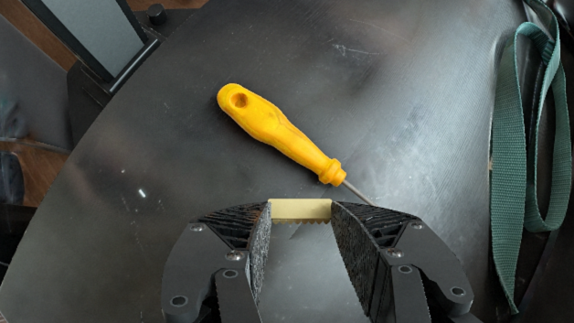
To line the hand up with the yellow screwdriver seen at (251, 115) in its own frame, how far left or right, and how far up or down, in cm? 3.0 left, then 4.7 up
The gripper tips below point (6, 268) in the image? no
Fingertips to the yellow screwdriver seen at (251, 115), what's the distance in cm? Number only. 7.2
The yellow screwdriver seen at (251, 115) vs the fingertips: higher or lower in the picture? higher
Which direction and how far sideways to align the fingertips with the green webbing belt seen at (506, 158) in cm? 18.2 right
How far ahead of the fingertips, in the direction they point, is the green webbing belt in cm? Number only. 5.3
